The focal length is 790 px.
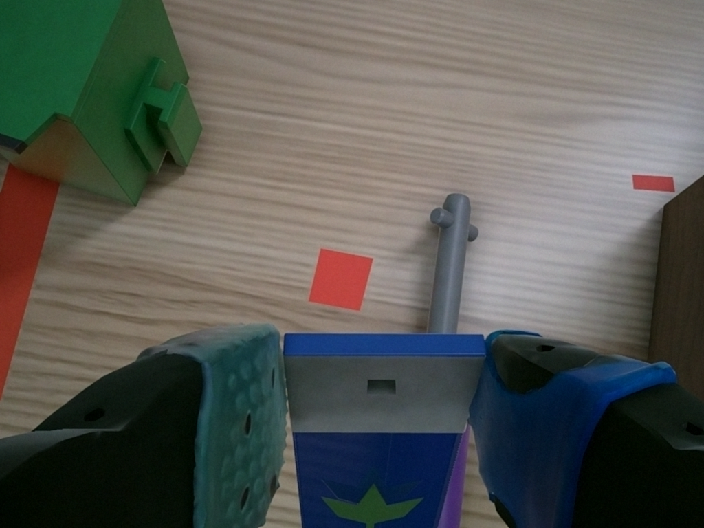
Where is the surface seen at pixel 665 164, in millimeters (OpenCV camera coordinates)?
(117, -37, 295)

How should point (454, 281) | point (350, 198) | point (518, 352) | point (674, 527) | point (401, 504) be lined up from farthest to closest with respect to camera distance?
1. point (350, 198)
2. point (454, 281)
3. point (401, 504)
4. point (518, 352)
5. point (674, 527)

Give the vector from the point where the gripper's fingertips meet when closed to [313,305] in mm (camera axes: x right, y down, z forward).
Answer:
(-17, 3, 159)

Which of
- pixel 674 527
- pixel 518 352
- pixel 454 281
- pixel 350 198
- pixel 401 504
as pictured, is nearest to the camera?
pixel 674 527

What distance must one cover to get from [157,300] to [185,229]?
0.088ft

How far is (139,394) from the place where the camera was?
0.078 metres

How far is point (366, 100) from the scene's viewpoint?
0.297 meters

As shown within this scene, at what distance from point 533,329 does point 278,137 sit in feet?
0.380

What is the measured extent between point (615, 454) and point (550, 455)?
1.0 cm

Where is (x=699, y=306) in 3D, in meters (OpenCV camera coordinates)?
(0.106, 0.013, 0.242)

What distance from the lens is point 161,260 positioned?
0.280m

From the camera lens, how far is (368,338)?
102 mm

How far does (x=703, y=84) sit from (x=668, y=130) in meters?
0.025

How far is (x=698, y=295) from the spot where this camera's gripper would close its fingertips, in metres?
0.163

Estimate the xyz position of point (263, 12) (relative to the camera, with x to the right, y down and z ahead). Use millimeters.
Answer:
(-34, -97, 305)

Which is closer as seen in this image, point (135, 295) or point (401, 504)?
point (401, 504)

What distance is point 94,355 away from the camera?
27.1cm

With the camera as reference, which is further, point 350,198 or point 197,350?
point 350,198

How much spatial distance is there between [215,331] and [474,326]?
0.633 feet

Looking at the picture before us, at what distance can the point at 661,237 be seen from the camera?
286mm

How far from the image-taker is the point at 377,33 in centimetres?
30.4

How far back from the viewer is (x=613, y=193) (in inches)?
11.47

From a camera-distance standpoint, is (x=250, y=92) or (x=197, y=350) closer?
(x=197, y=350)

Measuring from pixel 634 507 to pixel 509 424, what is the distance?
0.069 feet

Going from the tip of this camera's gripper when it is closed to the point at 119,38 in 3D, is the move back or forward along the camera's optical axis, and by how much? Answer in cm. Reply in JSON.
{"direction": "forward", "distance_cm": 10.6}

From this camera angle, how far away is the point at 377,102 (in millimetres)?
297

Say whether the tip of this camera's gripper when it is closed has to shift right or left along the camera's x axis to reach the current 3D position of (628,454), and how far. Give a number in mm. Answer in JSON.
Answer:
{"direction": "right", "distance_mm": 23}
